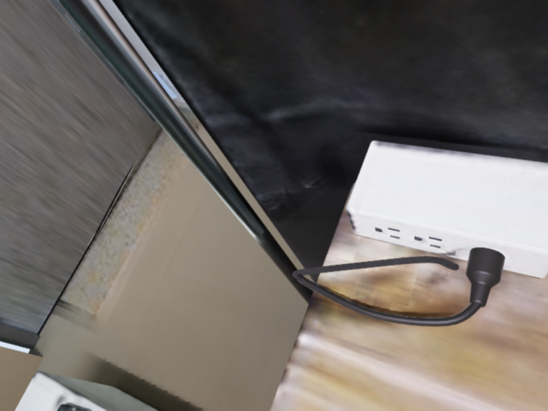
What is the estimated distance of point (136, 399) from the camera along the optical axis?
128.3 cm

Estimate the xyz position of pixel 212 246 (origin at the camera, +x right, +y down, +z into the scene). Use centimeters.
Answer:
(-21.1, 14.0, 146.9)

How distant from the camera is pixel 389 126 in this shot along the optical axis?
0.36 meters

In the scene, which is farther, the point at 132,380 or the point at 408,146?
the point at 132,380

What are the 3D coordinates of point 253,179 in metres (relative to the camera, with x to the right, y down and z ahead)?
(-0.023, -0.029, 0.477)

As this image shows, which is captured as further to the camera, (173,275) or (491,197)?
(173,275)

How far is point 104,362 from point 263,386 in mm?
553

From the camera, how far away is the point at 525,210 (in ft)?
0.96

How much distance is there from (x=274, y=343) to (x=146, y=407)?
0.40m

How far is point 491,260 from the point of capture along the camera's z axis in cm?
29.6

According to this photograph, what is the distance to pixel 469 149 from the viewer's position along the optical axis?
35.0 cm

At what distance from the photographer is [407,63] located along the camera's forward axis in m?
0.28

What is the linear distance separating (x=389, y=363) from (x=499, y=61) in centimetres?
21.3

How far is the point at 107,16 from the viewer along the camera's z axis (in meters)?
0.29

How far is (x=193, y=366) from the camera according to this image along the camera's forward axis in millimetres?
1285

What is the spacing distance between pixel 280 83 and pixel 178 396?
3.799 ft

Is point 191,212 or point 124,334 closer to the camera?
point 124,334
